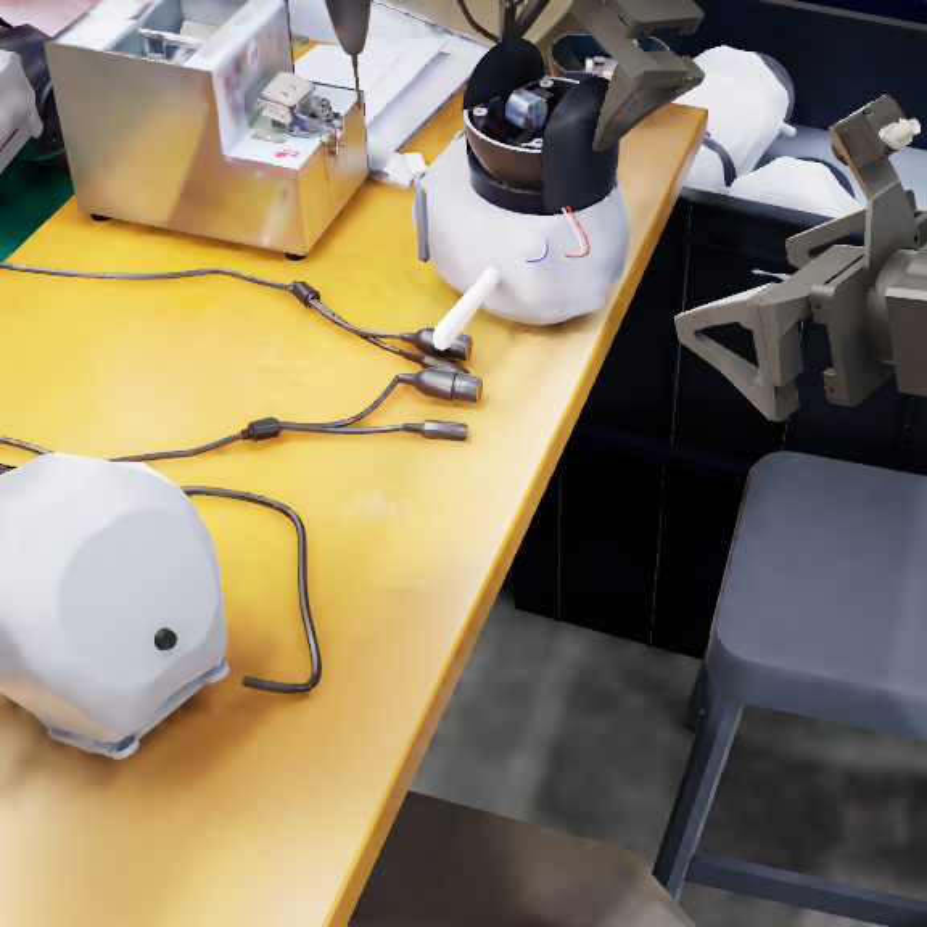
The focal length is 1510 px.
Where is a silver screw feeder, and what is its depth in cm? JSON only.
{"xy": [142, 90], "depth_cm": 103.2}
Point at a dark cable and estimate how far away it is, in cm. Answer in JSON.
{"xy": [435, 385], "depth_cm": 97.4}
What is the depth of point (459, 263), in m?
1.03
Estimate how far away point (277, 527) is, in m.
0.89
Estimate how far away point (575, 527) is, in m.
1.74
